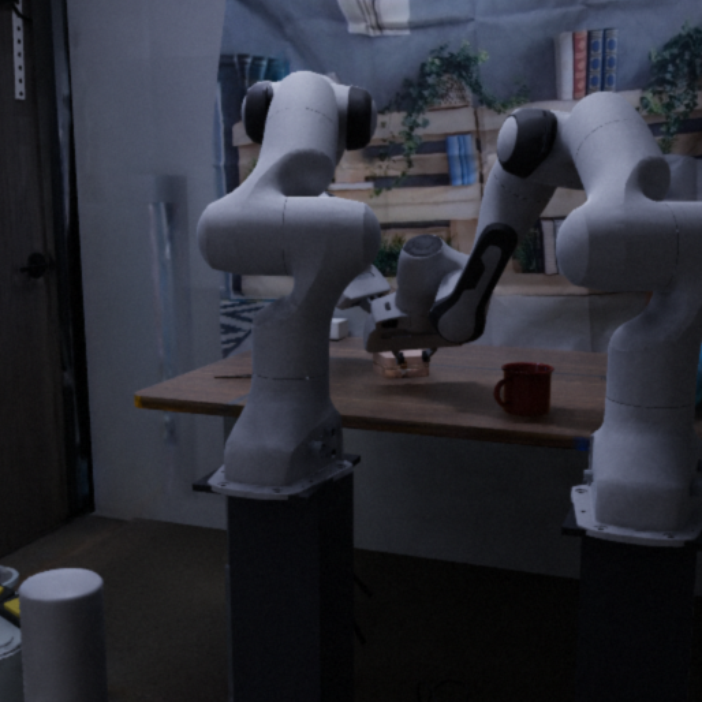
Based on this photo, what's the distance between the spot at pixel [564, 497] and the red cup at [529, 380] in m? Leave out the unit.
1.53

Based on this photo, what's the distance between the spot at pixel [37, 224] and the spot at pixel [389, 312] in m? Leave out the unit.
2.01

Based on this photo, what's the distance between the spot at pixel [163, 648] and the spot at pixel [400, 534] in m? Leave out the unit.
0.94

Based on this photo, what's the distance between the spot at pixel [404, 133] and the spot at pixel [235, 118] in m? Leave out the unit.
0.46

